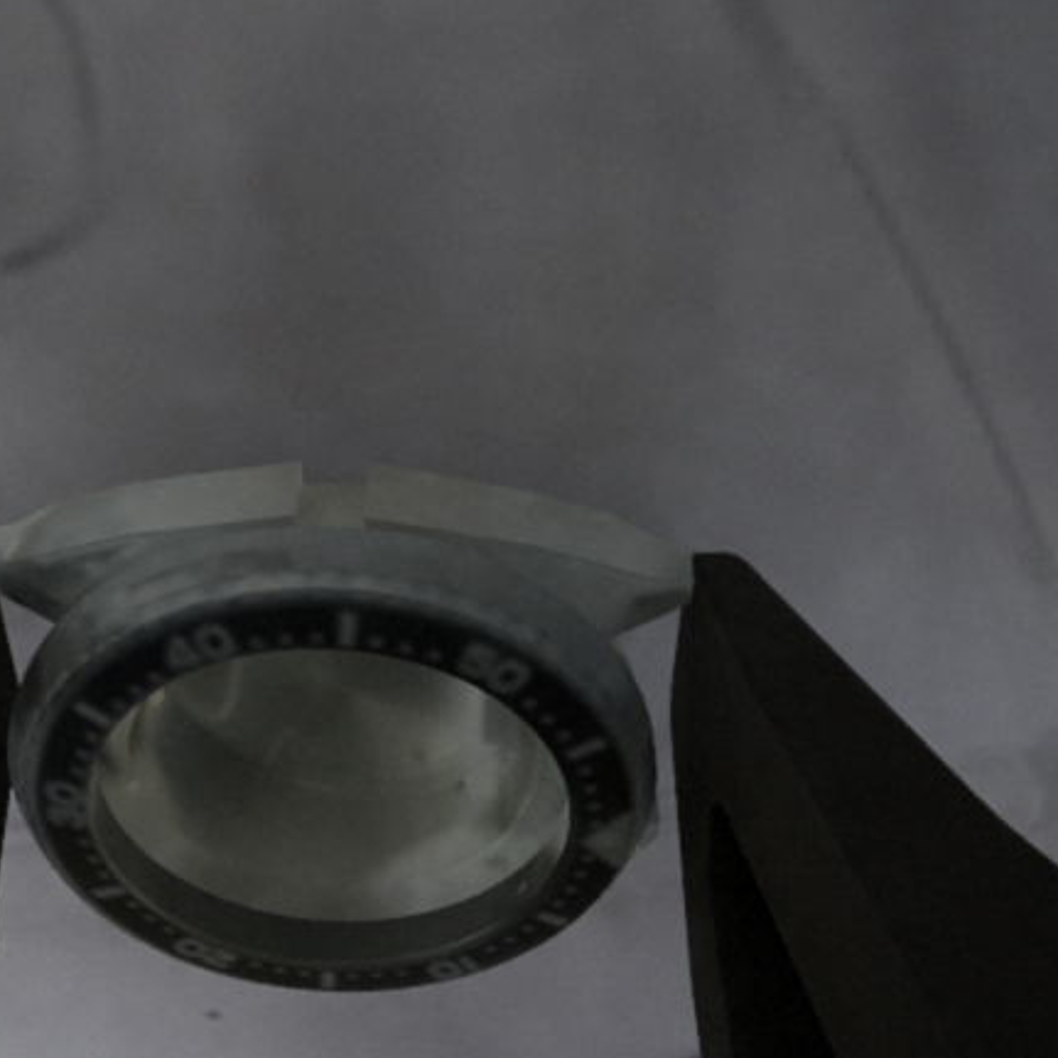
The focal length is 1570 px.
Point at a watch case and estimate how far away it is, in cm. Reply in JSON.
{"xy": [254, 698], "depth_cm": 10.2}
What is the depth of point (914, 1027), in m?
0.054
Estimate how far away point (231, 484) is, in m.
0.088
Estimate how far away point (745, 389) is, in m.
0.117
